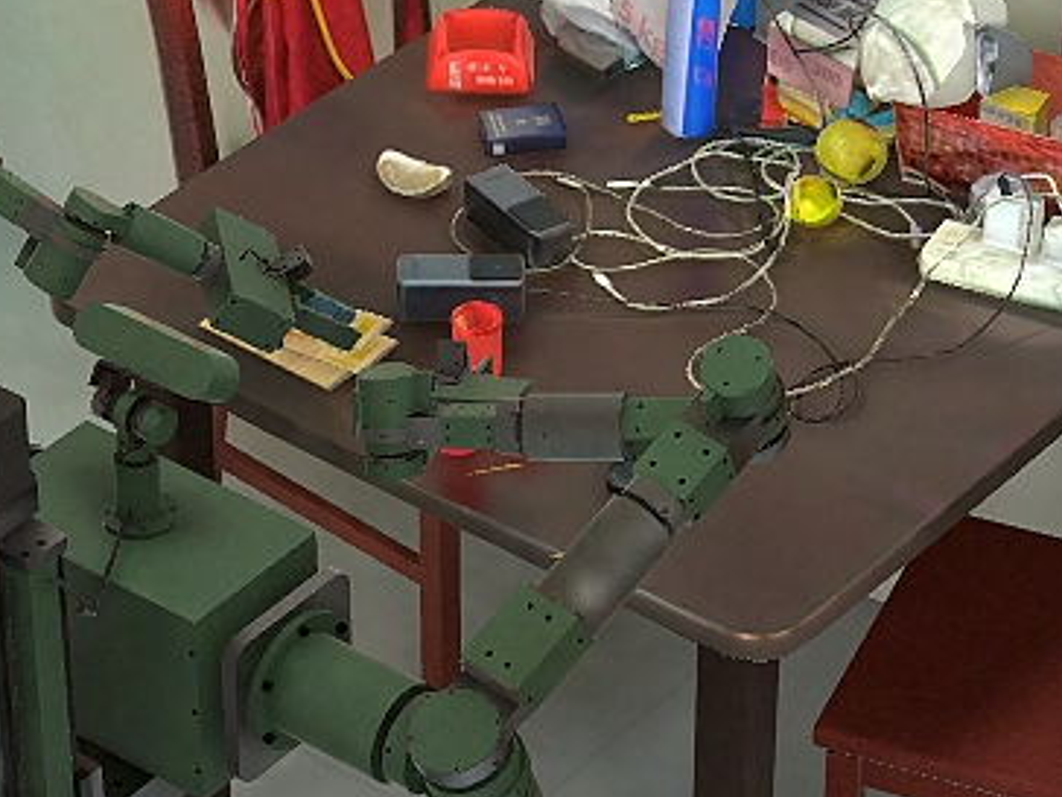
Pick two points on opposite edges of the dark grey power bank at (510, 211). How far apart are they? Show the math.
Actual span: about 13.7 cm
Opposite edges: (469, 177), (568, 259)
Apparent span = sqrt((568 - 469)^2 + (259 - 177)^2) = 129 px
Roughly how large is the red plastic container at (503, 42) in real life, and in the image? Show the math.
Actual span: about 11.3 cm
Opposite edges: (429, 51), (533, 51)
Apparent span = 533 - 429 = 104 px
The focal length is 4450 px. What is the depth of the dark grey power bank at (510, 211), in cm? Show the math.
Depth = focal length * actual span / apparent span = 4450 * 13.7 / 129 = 472.6 cm
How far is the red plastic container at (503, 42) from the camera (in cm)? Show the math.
Depth = focal length * actual span / apparent span = 4450 * 11.3 / 104 = 483.5 cm
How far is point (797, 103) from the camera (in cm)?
476.4
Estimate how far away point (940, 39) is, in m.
4.588
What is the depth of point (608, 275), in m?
4.543
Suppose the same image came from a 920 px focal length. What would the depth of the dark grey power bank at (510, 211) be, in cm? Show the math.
Depth = focal length * actual span / apparent span = 920 * 13.7 / 129 = 97.7 cm
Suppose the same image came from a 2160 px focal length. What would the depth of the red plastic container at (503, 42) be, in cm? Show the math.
Depth = focal length * actual span / apparent span = 2160 * 11.3 / 104 = 234.7 cm
